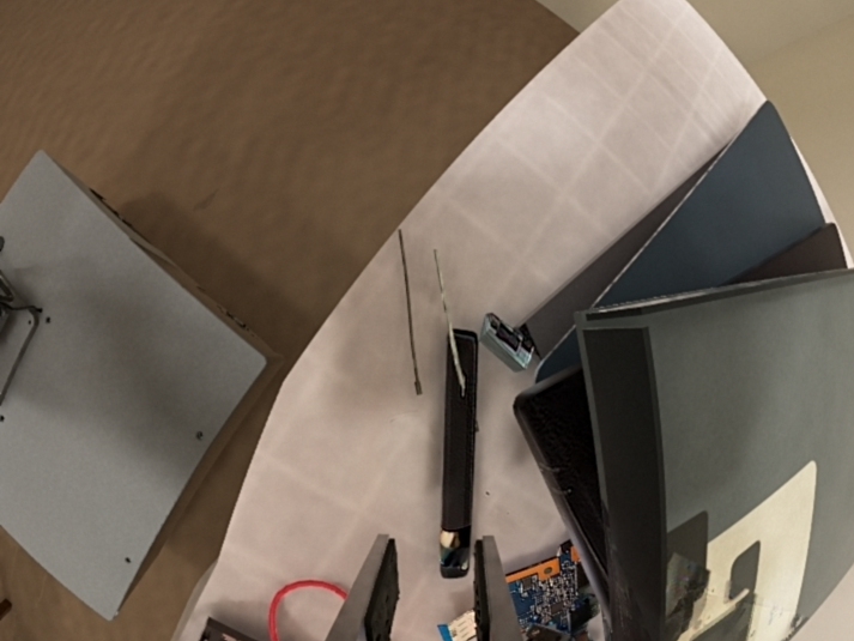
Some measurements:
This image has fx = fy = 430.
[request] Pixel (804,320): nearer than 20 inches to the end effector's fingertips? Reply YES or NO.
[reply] YES
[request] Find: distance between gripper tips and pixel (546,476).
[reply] about 5 centimeters
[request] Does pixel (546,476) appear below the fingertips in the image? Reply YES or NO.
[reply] NO
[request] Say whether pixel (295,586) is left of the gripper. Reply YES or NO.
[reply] YES
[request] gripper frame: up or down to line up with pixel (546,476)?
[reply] up
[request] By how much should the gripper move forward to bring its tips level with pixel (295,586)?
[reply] about 2 centimeters
